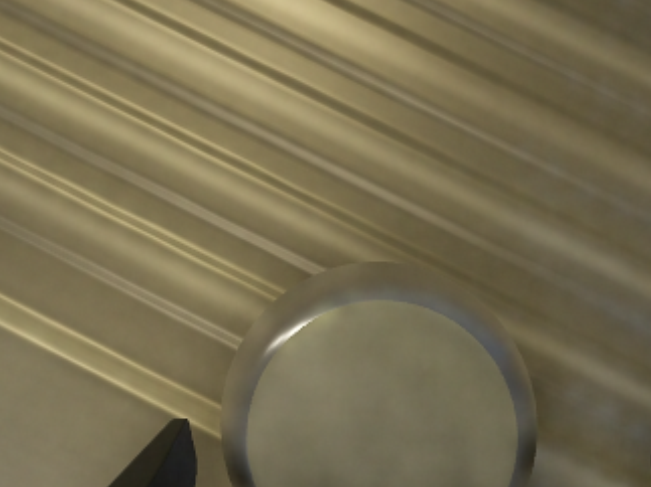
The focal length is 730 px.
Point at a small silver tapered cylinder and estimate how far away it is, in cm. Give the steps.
Pixel: (402, 369)
Endpoints: (220, 426), (538, 426)
Size in pixels = 538 − 220 = 318 px
Real size ≈ 5.0 cm
Distance from the camera = focal length × real size / size in pixels = 730 × 5.0 / 318 = 11.5 cm
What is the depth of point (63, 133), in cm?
17.0
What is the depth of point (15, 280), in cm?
16.8
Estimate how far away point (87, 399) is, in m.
0.162
